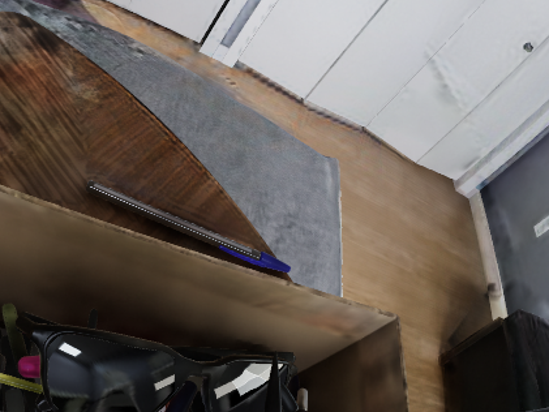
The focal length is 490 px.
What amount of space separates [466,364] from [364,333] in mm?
1742

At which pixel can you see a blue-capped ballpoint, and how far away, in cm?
[228, 244], 32.2 cm

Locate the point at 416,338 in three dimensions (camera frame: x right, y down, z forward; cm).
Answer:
(57.1, 52.9, 187.2)

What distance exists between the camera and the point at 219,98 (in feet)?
4.203

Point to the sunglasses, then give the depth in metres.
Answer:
(101, 386), 0.164 metres

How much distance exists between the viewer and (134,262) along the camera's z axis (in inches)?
7.06

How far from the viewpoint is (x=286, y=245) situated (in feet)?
3.564

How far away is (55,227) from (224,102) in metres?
1.162

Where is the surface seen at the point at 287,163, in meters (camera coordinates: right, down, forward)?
(0.034, -0.111, 1.294)

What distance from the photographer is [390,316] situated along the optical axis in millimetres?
219

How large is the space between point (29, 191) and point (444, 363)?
1.889m

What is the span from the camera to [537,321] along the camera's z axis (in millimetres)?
1603

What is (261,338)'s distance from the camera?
232 mm

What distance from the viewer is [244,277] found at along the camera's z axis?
189 mm

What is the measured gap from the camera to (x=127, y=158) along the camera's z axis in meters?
0.324

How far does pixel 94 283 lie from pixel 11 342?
0.173 feet
